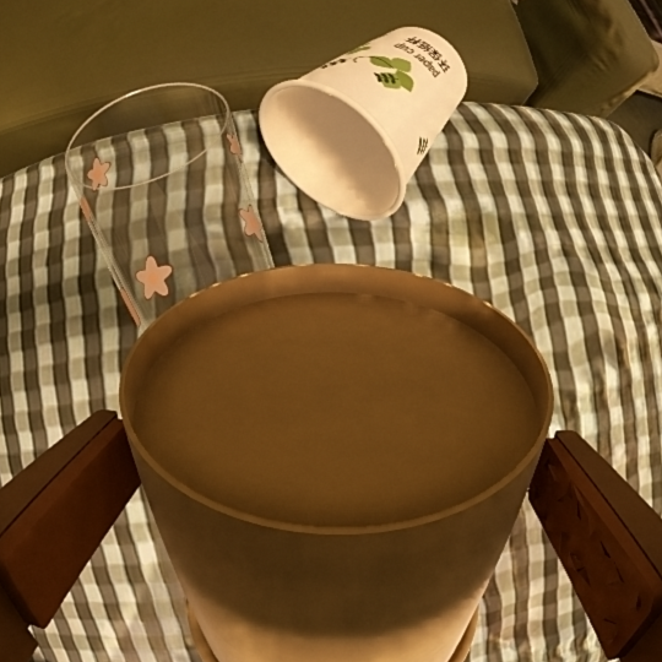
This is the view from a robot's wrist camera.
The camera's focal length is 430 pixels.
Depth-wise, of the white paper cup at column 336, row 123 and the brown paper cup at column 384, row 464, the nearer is the brown paper cup.
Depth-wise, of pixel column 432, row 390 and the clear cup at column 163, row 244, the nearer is pixel column 432, row 390.
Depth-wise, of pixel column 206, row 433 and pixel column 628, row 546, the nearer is pixel column 628, row 546.
